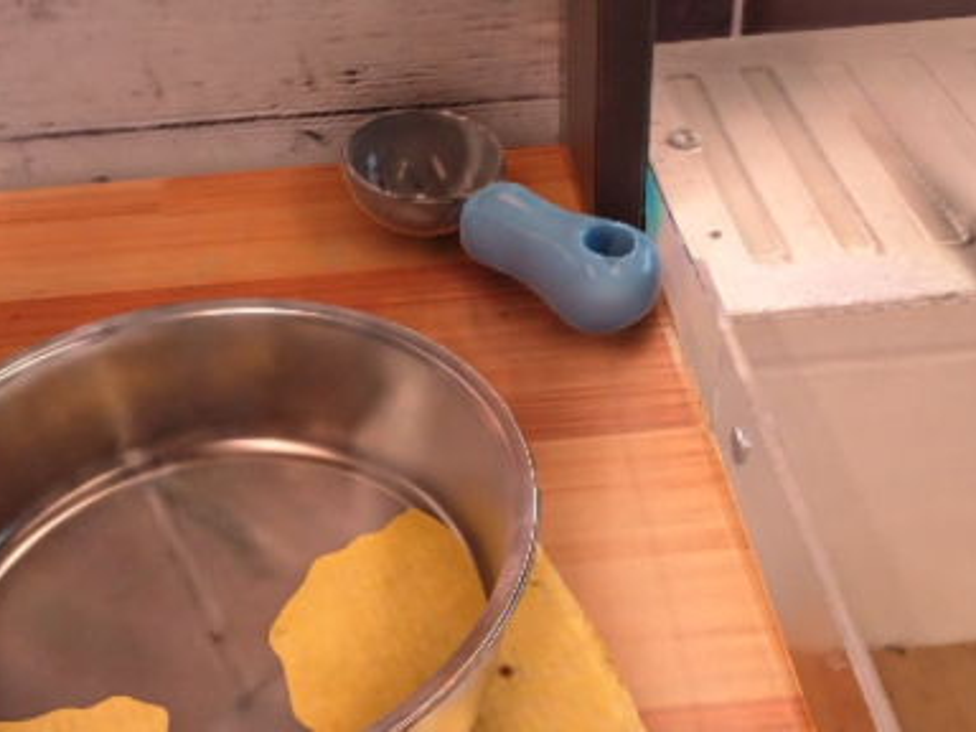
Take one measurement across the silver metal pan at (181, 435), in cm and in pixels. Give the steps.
True size ~ 6.6 cm
Opposite edges: (163, 305), (163, 709)
Size in the image = 709 - 305 = 404 px
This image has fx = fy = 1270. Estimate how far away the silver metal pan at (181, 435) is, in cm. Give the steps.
Depth = focal length * true size / size in the image = 1270 * 6.6 / 404 = 20.7 cm
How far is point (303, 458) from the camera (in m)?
0.22
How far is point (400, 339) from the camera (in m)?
0.20
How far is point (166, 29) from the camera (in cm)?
29.0
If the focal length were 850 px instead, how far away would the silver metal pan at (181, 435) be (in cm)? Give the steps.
Depth = focal length * true size / size in the image = 850 * 6.6 / 404 = 13.9 cm
